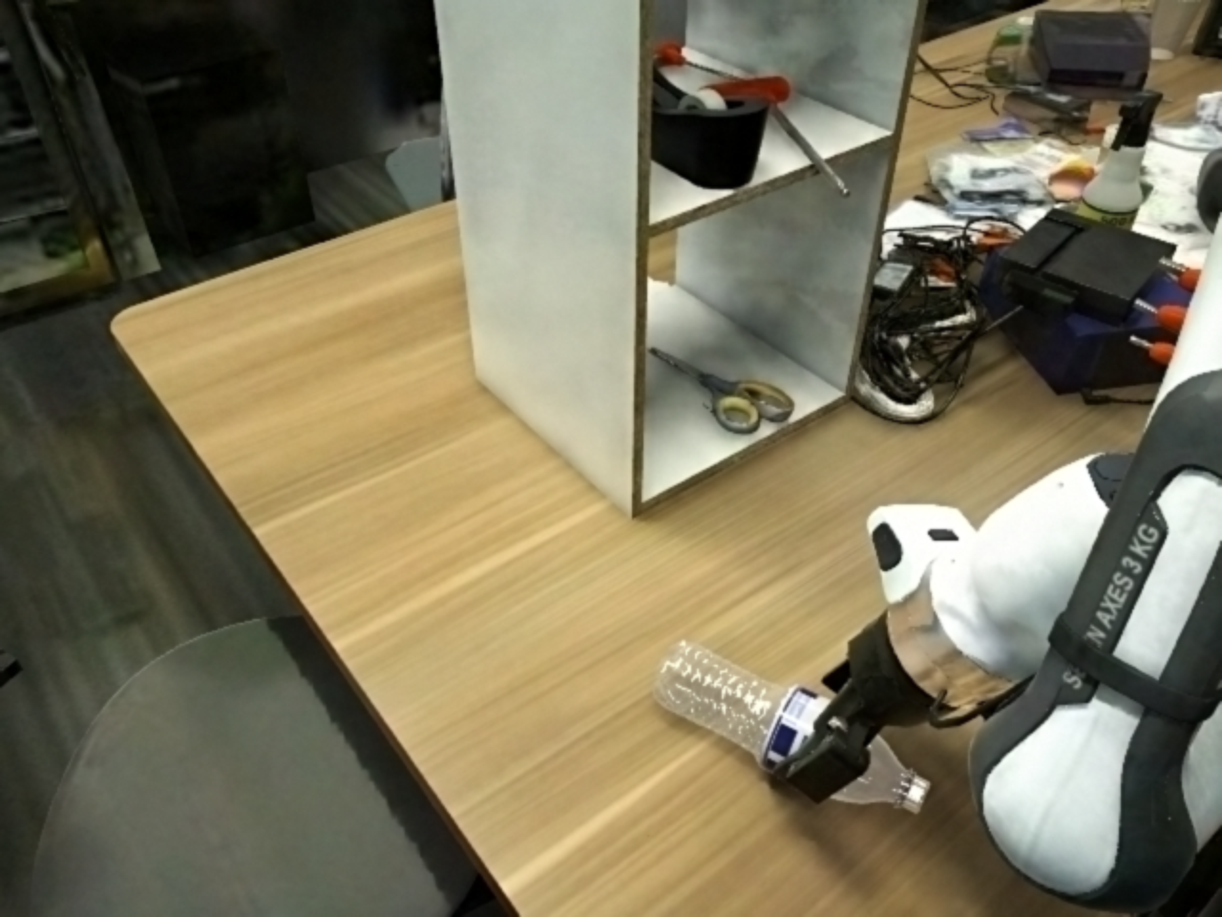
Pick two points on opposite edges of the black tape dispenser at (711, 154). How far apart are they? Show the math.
Actual size ≈ 6.4 cm
Opposite edges: (711, 109), (711, 189)
Size in the image = 189 - 109 = 80 px
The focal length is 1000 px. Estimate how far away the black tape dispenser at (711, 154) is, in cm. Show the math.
Distance from the camera = focal length × actual size / size in the image = 1000 × 6.4 / 80 = 80.0 cm
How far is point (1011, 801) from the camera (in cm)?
45.0
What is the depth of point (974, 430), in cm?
108.4
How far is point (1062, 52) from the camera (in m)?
1.83
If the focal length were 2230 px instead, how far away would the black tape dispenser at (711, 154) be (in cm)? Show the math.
Distance from the camera = focal length × actual size / size in the image = 2230 × 6.4 / 80 = 178.4 cm
